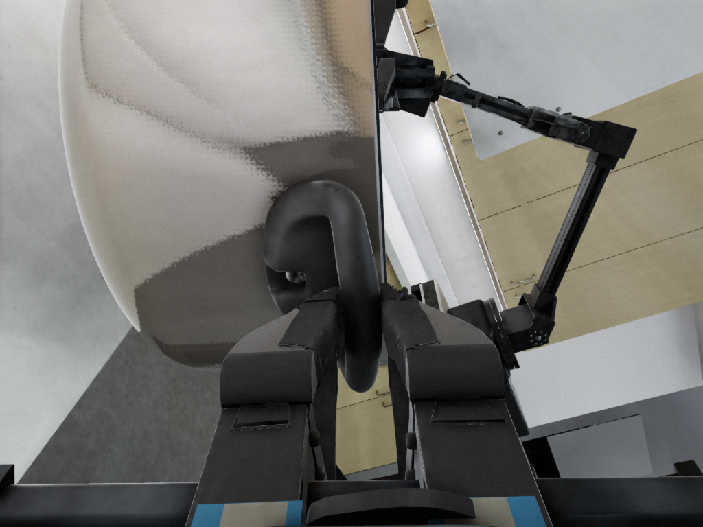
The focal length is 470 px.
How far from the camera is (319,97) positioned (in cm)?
18.5

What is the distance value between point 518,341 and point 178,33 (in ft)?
2.189

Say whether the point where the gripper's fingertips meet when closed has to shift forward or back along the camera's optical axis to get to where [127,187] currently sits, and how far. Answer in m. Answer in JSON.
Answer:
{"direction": "forward", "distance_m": 0.027}

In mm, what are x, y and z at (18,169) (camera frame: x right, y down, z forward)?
(-226, -63, 319)

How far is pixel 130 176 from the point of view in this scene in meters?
0.197

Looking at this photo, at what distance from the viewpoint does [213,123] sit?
19.0 cm

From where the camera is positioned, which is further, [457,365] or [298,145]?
[298,145]

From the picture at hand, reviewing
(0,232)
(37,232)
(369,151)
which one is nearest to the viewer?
(369,151)

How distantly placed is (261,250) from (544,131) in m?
0.573

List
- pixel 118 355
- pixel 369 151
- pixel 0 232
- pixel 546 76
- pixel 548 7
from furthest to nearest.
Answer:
1. pixel 118 355
2. pixel 546 76
3. pixel 548 7
4. pixel 0 232
5. pixel 369 151

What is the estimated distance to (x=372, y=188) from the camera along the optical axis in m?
0.192

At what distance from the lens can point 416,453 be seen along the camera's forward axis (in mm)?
86

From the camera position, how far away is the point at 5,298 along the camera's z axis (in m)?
0.280

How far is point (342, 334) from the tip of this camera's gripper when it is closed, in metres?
0.025

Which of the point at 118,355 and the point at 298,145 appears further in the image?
the point at 118,355

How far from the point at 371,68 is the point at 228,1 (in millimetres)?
65

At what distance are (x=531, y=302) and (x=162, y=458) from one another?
1.295 metres

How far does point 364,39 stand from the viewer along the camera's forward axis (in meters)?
0.183

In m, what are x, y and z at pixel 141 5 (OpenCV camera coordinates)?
(-0.087, -0.107, 0.194)

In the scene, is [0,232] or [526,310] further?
[526,310]

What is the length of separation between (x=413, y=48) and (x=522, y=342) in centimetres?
150.9

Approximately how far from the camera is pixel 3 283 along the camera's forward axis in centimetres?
28.2

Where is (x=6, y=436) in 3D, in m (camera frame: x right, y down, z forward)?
(-0.186, 0.093, 0.254)

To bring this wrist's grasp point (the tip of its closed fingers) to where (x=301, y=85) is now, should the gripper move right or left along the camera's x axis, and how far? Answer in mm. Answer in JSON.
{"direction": "left", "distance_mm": 23}

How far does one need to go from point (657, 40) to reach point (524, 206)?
1.209 metres

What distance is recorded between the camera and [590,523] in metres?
0.078

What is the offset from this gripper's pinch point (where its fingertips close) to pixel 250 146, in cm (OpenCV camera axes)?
(-4.4, -5.8, 1.9)
